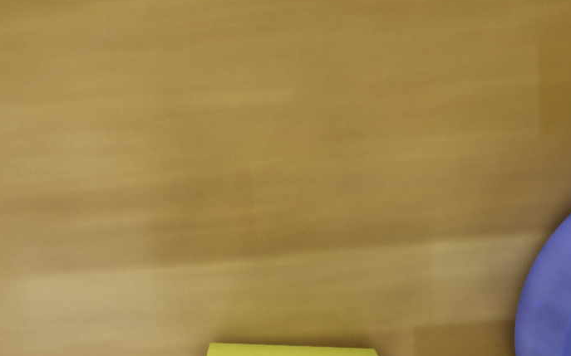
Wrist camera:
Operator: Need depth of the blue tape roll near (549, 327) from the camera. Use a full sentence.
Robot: The image puts the blue tape roll near (549, 327) at a depth of 13 centimeters.
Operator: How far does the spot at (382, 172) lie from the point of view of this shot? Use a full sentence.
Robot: Measured from the camera, the spot at (382, 172) is 14 centimeters away.
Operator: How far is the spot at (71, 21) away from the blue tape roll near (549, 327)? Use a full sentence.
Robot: The vector from the spot at (71, 21) to the blue tape roll near (549, 327) has a length of 16 centimeters.
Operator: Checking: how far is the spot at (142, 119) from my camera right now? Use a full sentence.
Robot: The depth of the spot at (142, 119) is 14 centimeters.
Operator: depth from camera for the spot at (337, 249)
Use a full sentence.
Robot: The distance from the camera to the spot at (337, 249) is 15 centimeters.
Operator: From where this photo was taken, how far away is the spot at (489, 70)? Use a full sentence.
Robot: The image puts the spot at (489, 70) at a depth of 14 centimeters.
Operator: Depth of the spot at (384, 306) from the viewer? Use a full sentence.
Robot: The estimated depth of the spot at (384, 306) from the camera is 15 centimeters.
